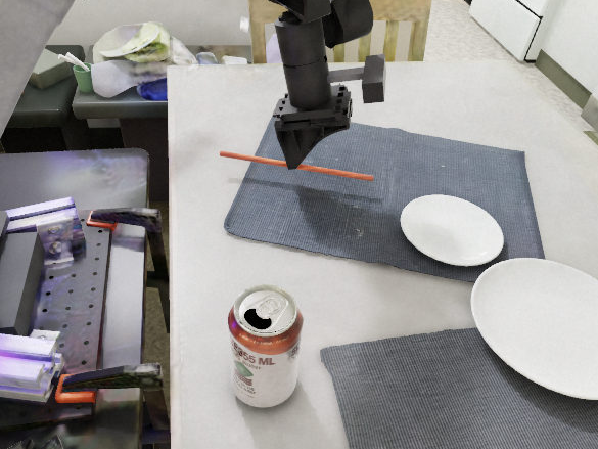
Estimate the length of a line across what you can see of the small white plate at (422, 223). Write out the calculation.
Physical span ≈ 13.9 cm
Edge pixels: (401, 213), (502, 247)
Span in the image = √((502 − 401)² + (247 − 213)²) = 107 px
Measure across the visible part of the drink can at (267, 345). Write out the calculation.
Physical span ≈ 6.2 cm
Edge pixels: (230, 345), (300, 345)
Span in the image = 300 − 230 = 70 px
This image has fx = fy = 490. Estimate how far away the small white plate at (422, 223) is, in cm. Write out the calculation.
Distance from the camera = focal length × physical span / span in the image = 490 × 13.9 / 107 = 63.7 cm
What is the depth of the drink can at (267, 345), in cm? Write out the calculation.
Distance from the camera = focal length × physical span / span in the image = 490 × 6.2 / 70 = 43.4 cm
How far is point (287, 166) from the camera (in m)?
0.72
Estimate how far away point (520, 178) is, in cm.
78.8
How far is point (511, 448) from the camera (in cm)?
47.3
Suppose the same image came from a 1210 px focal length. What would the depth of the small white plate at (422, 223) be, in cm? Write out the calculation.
Distance from the camera = focal length × physical span / span in the image = 1210 × 13.9 / 107 = 157.2 cm
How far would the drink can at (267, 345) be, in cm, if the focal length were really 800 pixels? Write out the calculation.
Distance from the camera = focal length × physical span / span in the image = 800 × 6.2 / 70 = 70.9 cm
